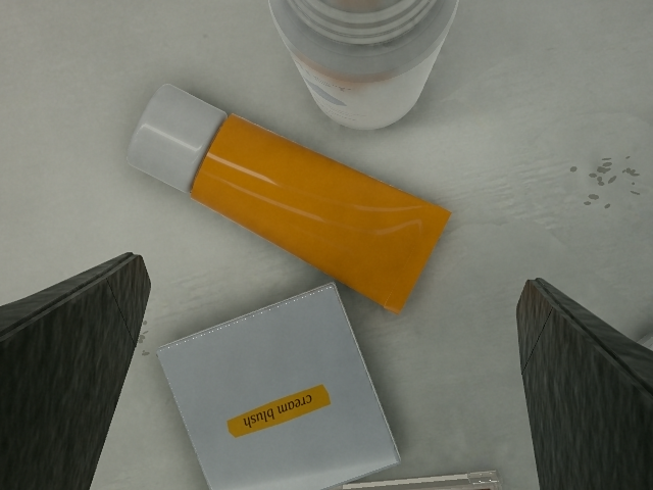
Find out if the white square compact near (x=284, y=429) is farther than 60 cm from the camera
no
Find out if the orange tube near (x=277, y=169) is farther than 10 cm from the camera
yes
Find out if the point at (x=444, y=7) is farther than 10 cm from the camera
yes
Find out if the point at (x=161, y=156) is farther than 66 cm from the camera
no
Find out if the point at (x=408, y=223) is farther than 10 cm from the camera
yes
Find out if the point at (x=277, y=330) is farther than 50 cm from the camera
no
